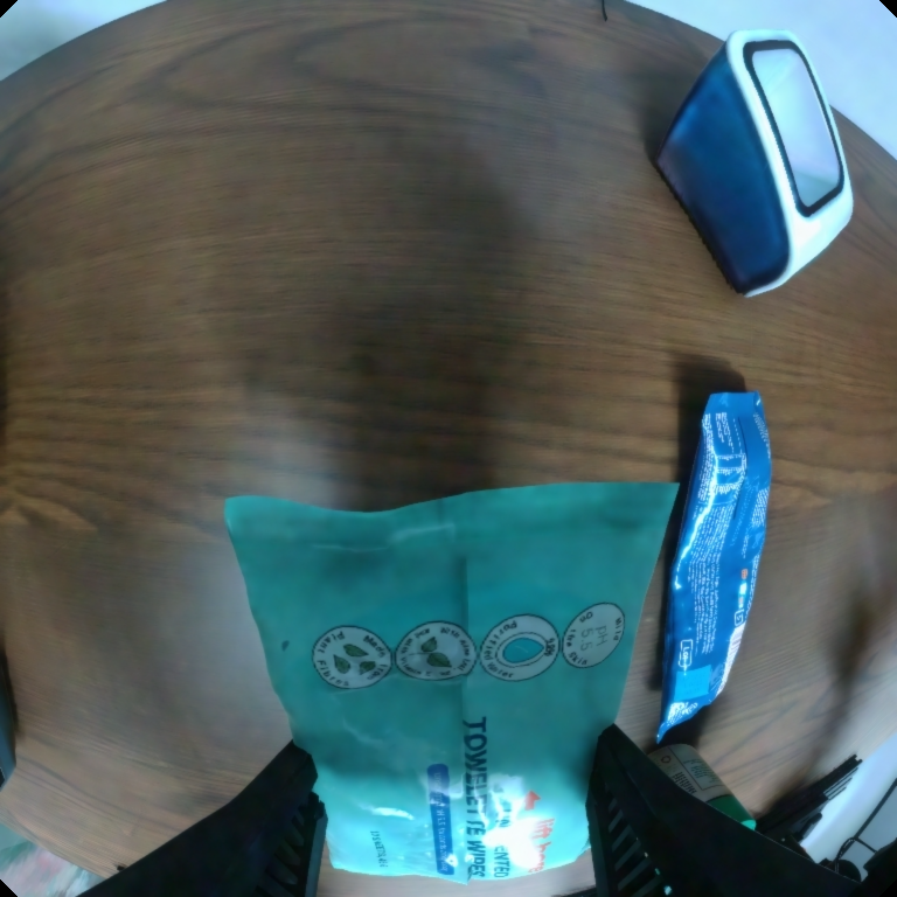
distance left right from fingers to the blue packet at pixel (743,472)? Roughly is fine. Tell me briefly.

13 cm right.

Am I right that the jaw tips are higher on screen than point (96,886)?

Yes.

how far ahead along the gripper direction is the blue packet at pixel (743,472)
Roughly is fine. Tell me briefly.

About 9 cm, forward only.

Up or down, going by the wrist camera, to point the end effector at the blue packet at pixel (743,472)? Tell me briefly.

Nudge it up.

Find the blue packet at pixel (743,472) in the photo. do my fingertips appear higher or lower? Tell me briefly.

In the photo, the fingertips appear lower than the blue packet at pixel (743,472).

